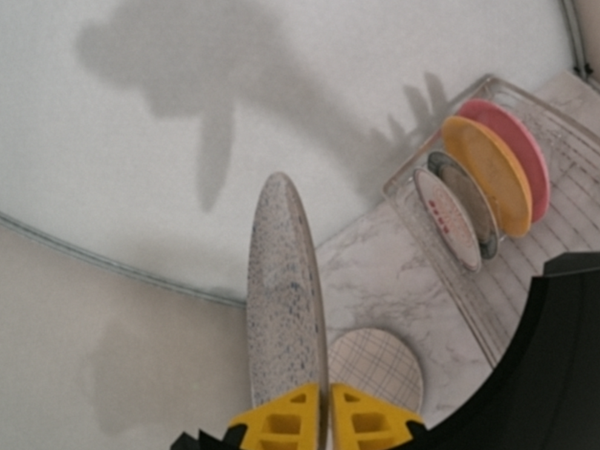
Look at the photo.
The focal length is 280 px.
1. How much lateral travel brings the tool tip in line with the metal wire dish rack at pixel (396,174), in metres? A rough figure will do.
right 0.14
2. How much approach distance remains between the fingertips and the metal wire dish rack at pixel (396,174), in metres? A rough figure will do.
0.40
